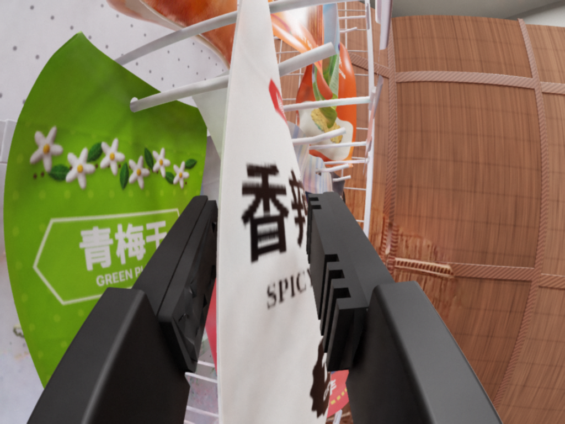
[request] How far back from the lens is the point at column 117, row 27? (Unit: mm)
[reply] 269
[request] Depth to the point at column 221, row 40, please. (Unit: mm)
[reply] 153
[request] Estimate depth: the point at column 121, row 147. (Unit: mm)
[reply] 116
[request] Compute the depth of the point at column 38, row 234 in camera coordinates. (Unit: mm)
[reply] 76
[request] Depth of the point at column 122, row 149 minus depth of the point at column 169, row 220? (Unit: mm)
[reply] -36
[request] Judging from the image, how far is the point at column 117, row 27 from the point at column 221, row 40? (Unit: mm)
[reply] 250
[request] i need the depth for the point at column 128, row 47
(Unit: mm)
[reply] 297
